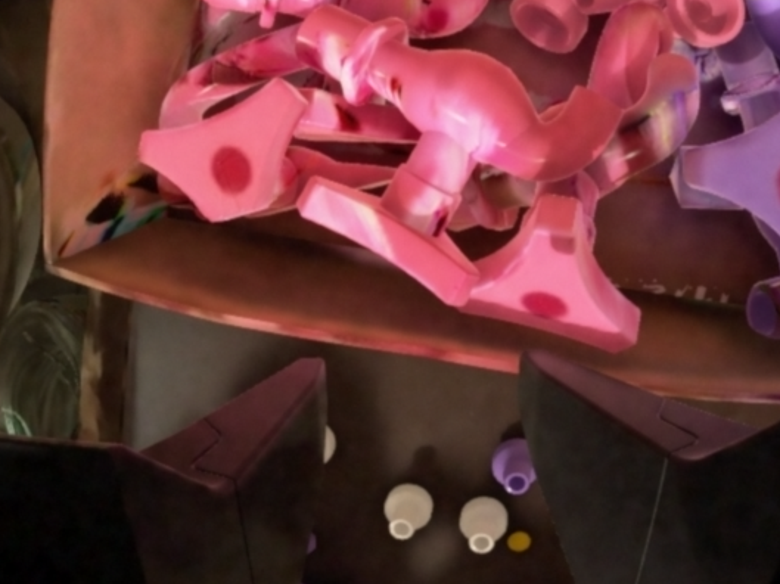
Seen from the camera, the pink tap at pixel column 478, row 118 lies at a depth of 6.0 inches.
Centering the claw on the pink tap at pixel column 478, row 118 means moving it 0.7 inches to the right and 1.7 inches up.
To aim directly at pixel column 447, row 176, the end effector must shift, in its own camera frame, up.
